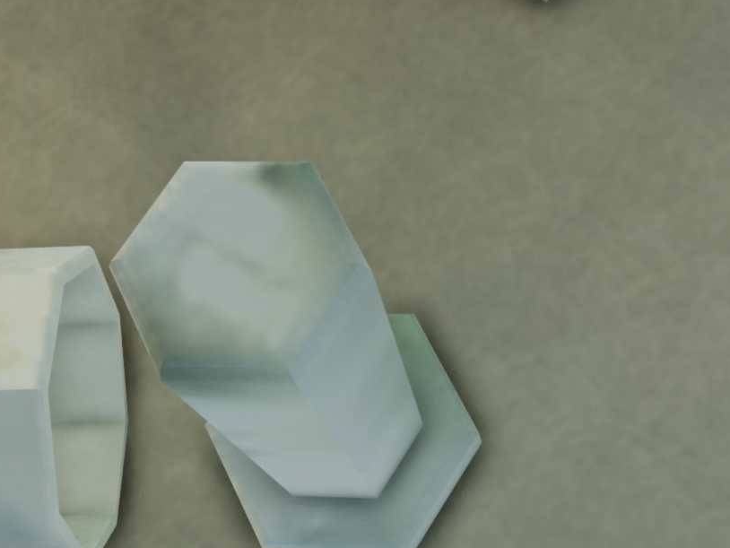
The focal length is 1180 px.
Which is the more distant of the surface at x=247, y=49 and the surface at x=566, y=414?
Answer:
surface at x=247, y=49
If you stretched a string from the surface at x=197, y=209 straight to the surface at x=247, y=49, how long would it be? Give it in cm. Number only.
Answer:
15.7
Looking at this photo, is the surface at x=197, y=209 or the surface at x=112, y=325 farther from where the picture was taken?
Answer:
surface at x=112, y=325
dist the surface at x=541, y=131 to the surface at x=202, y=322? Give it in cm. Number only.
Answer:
15.4
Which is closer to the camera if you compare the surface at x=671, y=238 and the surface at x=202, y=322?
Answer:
surface at x=202, y=322
